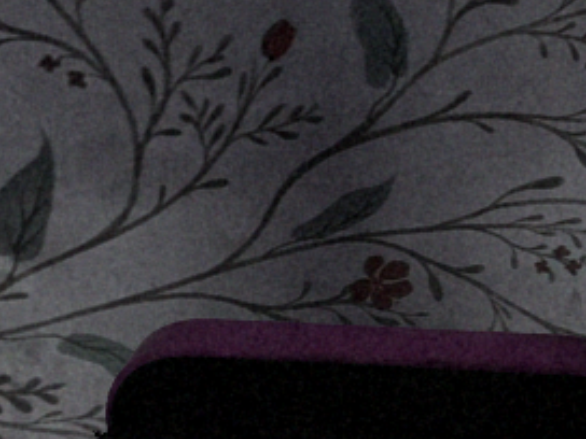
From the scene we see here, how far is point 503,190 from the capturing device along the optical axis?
152 millimetres

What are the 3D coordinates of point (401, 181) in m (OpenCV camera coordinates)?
(0.028, -0.010, 0.153)

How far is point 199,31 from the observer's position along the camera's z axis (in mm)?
143

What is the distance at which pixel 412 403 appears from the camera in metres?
0.077

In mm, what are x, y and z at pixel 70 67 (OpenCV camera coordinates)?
(-50, -35, 147)

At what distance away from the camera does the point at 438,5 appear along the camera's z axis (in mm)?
138

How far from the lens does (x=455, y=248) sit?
0.158 meters

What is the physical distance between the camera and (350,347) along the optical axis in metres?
0.078

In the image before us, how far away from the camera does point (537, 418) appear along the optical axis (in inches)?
2.94

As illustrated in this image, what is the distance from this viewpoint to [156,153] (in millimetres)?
153

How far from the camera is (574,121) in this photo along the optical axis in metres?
0.146
